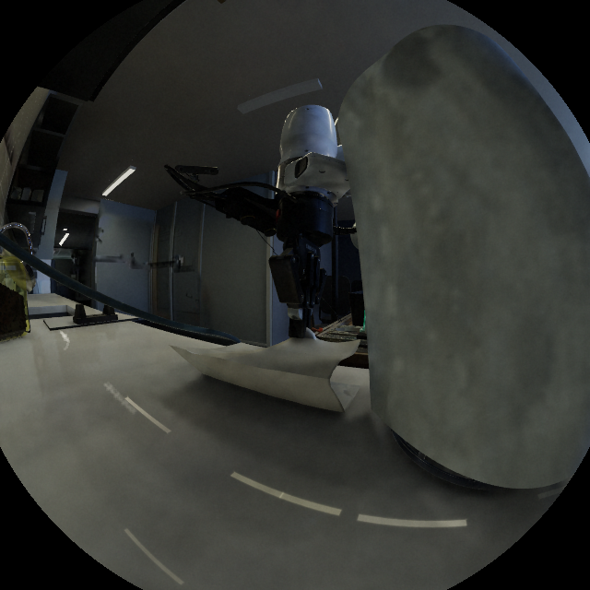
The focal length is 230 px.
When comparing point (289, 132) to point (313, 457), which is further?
point (289, 132)

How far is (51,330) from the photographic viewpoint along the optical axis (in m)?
0.324

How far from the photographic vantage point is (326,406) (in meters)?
0.179

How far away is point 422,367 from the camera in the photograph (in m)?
0.103

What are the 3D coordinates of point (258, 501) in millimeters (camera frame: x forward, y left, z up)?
(85, 19, -109)

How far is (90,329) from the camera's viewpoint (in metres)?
0.402

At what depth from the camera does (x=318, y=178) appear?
23.1 cm

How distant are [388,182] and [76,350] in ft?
1.579

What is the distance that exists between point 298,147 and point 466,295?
0.277 m

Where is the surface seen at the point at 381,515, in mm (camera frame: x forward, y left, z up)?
(70, -43, -110)

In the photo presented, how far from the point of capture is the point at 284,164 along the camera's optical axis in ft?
0.878

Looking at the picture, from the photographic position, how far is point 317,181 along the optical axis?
237 millimetres

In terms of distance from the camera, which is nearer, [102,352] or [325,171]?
[325,171]

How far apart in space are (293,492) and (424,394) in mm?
89

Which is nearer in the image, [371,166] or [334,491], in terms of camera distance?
[334,491]

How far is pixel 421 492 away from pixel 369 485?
0.105ft

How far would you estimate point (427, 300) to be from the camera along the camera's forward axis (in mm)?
102
